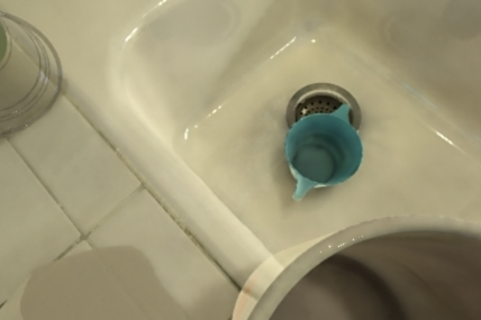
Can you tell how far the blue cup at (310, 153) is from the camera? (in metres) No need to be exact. 0.46
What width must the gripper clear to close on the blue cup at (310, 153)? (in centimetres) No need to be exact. 10
